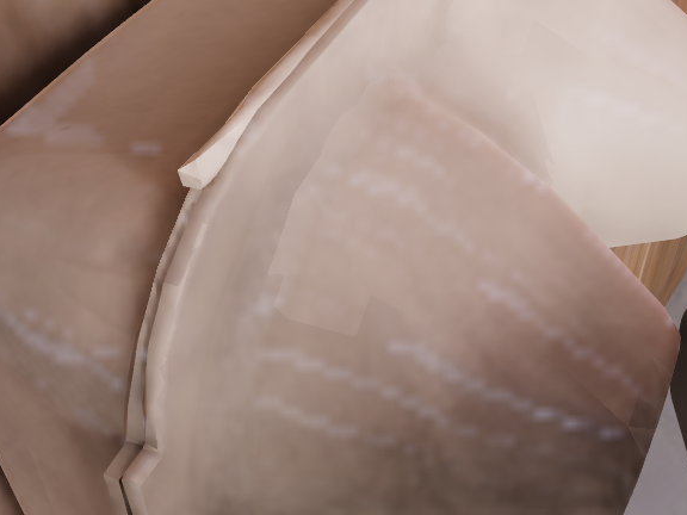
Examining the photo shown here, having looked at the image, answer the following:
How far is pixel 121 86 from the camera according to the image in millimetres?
87

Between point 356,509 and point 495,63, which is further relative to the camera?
point 495,63

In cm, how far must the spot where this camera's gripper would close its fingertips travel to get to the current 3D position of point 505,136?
3.5

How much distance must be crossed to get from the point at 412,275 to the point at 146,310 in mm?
21

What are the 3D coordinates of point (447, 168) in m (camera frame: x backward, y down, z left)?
(-0.077, -0.007, -0.009)

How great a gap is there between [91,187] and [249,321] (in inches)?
0.67

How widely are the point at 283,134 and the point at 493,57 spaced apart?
0.125 ft

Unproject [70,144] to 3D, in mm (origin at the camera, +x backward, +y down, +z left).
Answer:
(-80, -10, 24)

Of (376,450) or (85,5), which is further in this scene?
(85,5)

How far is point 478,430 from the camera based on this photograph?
73mm

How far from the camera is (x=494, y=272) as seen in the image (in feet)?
0.242

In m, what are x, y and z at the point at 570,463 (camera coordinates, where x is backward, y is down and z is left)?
(-0.075, 0.017, -0.018)

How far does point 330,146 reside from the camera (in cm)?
7.5

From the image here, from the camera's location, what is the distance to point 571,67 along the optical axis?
3.98 inches

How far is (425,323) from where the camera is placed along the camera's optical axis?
0.072 metres

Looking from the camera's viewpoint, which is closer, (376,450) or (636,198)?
(376,450)

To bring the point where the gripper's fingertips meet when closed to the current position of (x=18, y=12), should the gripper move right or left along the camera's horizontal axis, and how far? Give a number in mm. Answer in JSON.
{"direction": "left", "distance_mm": 28}

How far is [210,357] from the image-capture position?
7.0cm

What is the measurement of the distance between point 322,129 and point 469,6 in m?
0.034

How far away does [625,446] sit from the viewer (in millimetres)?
76

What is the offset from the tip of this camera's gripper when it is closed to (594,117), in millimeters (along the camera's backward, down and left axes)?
(-10, -25, -38)

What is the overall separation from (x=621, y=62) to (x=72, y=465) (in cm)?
7.1

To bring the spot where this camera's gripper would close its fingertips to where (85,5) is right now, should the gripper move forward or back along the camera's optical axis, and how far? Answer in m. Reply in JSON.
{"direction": "forward", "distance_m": 0.023}

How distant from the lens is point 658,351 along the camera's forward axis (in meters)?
0.079
